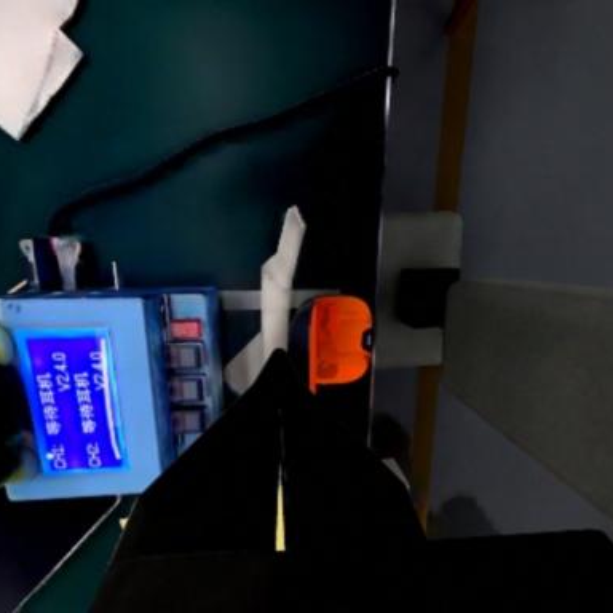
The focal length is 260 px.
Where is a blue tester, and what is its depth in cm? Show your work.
Pixel: (142, 399)
Endpoints: (24, 239), (70, 497)
Apparent size = √((70 - 24)² + (497 - 239)²) = 262 px
Actual size ≈ 13.7 cm
Distance from the camera = focal length × actual size / apparent size = 260 × 13.7 / 262 = 13.6 cm
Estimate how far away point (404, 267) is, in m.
0.75
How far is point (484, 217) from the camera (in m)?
0.94
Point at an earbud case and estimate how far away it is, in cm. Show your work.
Pixel: (331, 342)
Endpoints: (329, 295), (329, 384)
Apparent size = 384 - 295 = 89 px
Actual size ≈ 5.7 cm
Distance from the camera = focal length × actual size / apparent size = 260 × 5.7 / 89 = 16.7 cm
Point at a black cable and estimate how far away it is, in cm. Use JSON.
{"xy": [339, 90], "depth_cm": 14.4}
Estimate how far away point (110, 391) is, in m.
0.13
